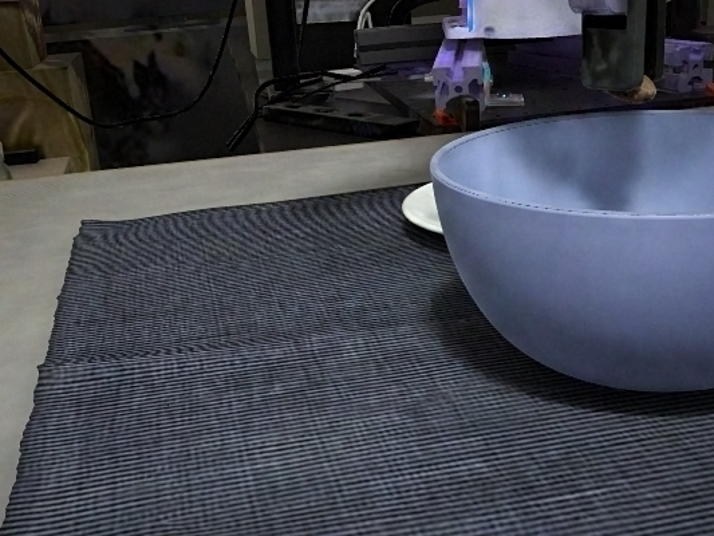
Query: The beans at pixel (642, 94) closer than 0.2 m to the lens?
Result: no
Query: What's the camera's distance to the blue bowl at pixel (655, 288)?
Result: approximately 0.265 m
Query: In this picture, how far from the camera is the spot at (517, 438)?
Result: approximately 0.297 m
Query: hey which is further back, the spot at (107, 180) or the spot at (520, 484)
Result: the spot at (107, 180)
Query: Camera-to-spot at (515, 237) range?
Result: approximately 0.280 m
